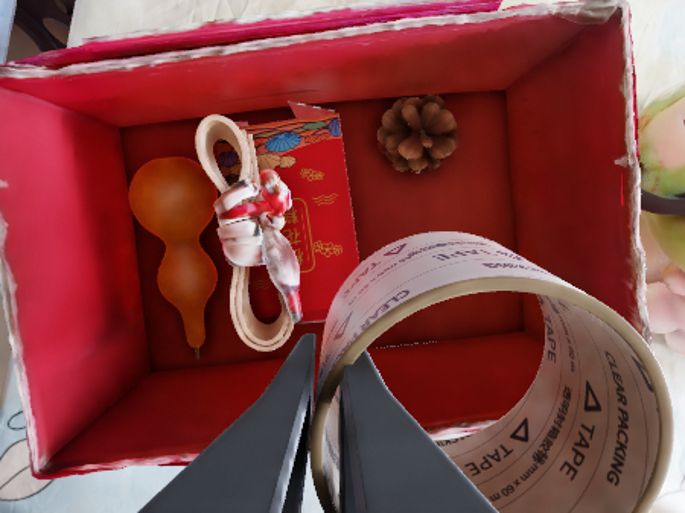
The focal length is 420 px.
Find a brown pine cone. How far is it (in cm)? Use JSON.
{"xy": [411, 145], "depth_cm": 25.8}
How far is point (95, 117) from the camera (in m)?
0.260
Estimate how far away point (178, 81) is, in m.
0.209
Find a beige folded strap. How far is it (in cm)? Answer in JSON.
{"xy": [248, 239], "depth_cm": 21.2}
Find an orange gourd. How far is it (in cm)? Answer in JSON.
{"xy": [166, 201], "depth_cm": 24.4}
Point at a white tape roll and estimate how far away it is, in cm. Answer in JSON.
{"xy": [579, 407], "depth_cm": 11.9}
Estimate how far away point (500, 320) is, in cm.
30.2
